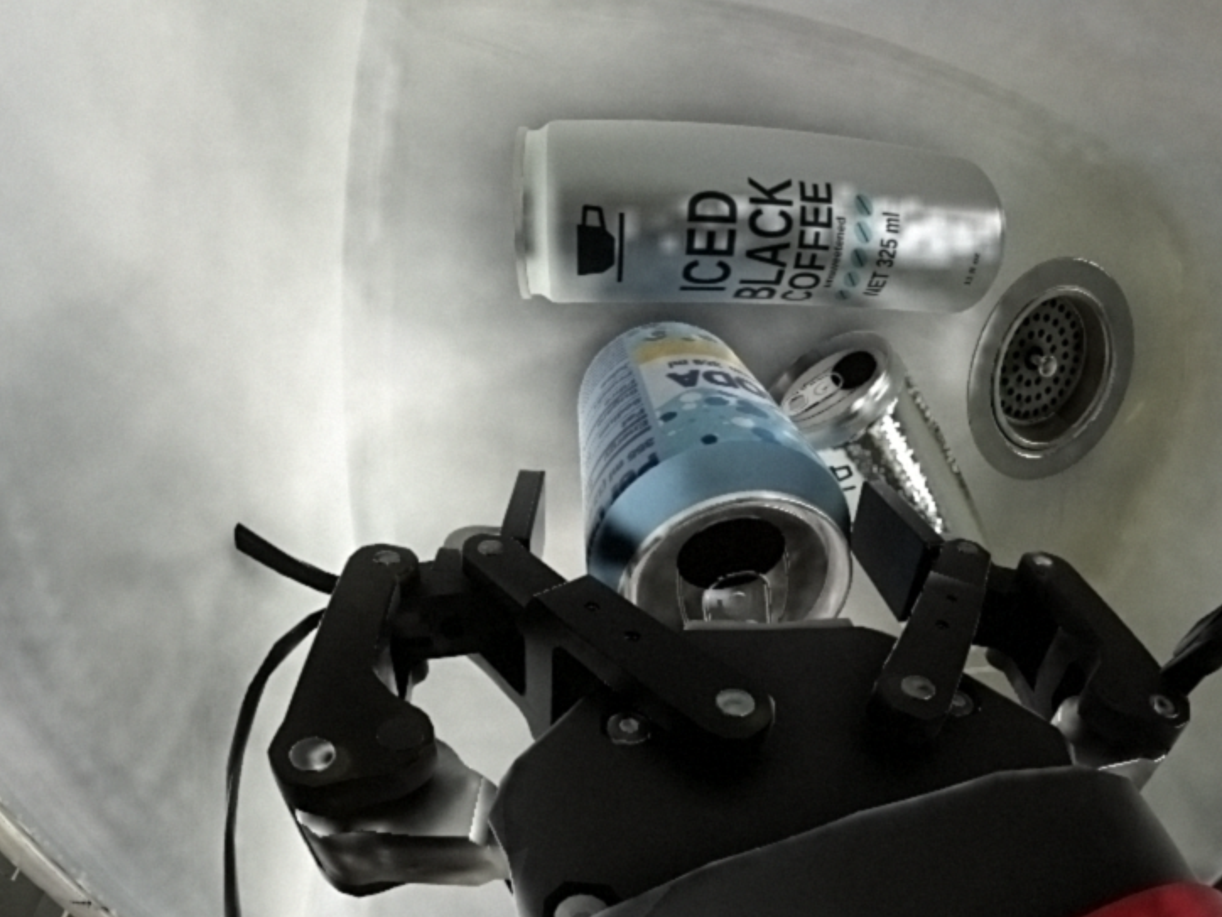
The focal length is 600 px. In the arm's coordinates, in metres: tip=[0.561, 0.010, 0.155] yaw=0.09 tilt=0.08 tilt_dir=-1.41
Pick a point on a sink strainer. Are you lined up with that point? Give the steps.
Sink strainer: at (1040, 379)
Where the gripper would land: (676, 407)
Error right in the picture ≈ 0.207 m
Error up in the picture ≈ 0.012 m
Picture right, in the arm's axes = (cos(yaw), sin(yaw)) = (cos(0.09), sin(0.09)) = (0.996, 0.090)
Picture up, in the arm's axes = (-sin(yaw), cos(yaw)) = (-0.090, 0.996)
Move = error right × picture right + error up × picture up = 0.207 × (0.996, 0.090) + 0.012 × (-0.090, 0.996) = (0.205, 0.031) m
New position = tip + move = (0.561, 0.010) + (0.205, 0.031) = (0.766, 0.041) m
Distance to move = √(0.205² + 0.031²) = 0.207 m
Lined up (within 0.02 m)? 0.207 ≥ 0.02, so no
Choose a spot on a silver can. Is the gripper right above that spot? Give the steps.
Silver can: at (603, 227)
Where the gripper would land: (676, 407)
Error right in the picture ≈ -0.031 m
Error up in the picture ≈ 0.070 m
Picture right, in the arm's axes = (cos(yaw), sin(yaw)) = (cos(0.09), sin(0.09)) = (0.996, 0.090)
Picture up, in the arm's axes = (-sin(yaw), cos(yaw)) = (-0.090, 0.996)
Move = error right × picture right + error up × picture up = -0.031 × (0.996, 0.090) + 0.070 × (-0.090, 0.996) = (-0.037, 0.067) m
New position = tip + move = (0.561, 0.010) + (-0.037, 0.067) = (0.524, 0.077) m
Distance to move = √((-0.037)² + 0.067²) = 0.077 m
Lined up (within 0.02 m)? 0.077 ≥ 0.02, so no
